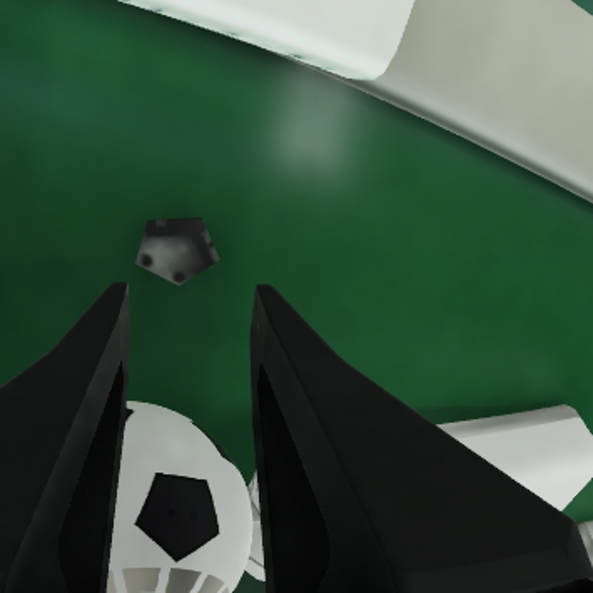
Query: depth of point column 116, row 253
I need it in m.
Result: Around 0.135 metres
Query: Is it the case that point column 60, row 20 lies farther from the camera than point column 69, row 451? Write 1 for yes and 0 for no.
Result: 1
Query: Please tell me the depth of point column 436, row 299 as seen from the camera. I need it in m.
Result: Around 0.159 metres
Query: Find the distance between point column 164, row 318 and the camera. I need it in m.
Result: Around 0.150 metres
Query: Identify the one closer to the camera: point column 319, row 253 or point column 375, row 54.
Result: Point column 375, row 54
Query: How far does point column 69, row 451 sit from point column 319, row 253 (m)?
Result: Around 0.090 metres
